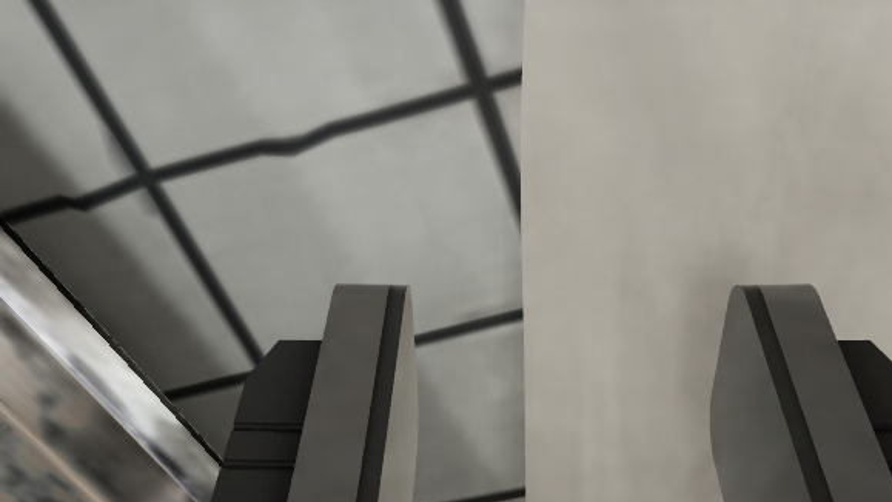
L/R offset to the spot at pixel [467, 196] from the tips?
1.1cm to the left
In this picture, the spot at pixel [718, 159] is left of the gripper or right?
Right
How far ahead of your fingertips is the spot at pixel [718, 159], counting only the way the gripper faces?
4.8cm
Quick one: fingertip distance to the spot at pixel [570, 168]?
4.7cm
How far forward along the approach axis does the spot at pixel [467, 196] sit relative to the gripper's fingertips?
4.8cm
